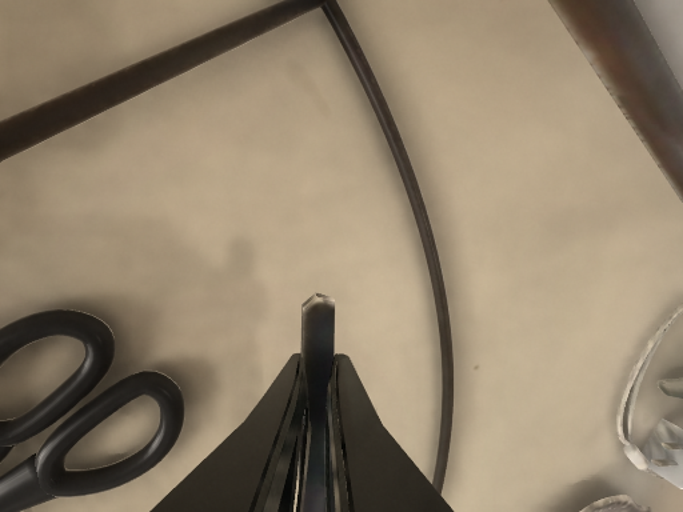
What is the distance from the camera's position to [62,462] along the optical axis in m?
0.12

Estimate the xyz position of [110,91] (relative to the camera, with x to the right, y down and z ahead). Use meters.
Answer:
(-0.051, -0.036, 0.073)

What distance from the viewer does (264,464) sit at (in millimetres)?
52

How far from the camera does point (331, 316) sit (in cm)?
9.1

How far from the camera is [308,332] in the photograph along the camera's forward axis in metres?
0.09

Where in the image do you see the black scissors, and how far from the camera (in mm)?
(16, 491), 116 mm

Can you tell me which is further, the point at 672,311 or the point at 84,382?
the point at 672,311

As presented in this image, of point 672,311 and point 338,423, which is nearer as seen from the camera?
point 338,423

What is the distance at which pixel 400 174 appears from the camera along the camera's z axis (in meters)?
0.14

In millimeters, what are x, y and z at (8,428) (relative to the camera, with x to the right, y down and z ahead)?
(-113, 59, 112)

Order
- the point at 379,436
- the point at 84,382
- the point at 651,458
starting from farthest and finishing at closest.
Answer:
1. the point at 651,458
2. the point at 84,382
3. the point at 379,436

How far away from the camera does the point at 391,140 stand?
0.13 meters

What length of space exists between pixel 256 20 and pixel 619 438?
1.041ft

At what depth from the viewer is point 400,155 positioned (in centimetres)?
13.4

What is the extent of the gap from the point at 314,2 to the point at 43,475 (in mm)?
190

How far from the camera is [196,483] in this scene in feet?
0.16

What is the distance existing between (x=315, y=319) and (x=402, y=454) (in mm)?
42

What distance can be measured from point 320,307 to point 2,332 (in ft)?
0.34
